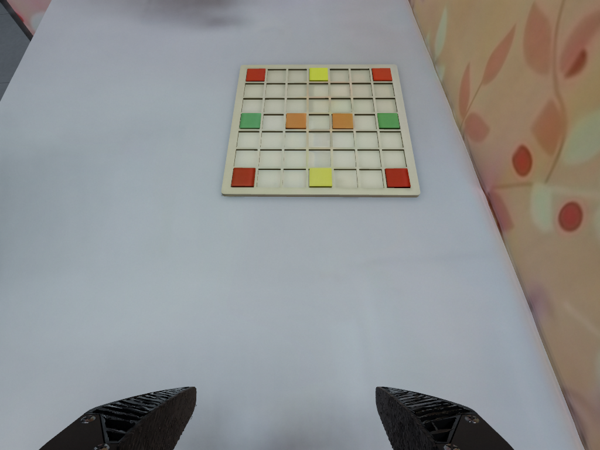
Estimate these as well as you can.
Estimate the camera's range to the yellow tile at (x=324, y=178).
37.1 centimetres

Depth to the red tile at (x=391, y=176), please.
37.1 centimetres

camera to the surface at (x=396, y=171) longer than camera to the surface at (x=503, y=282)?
yes

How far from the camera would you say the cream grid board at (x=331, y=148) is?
39.3 centimetres

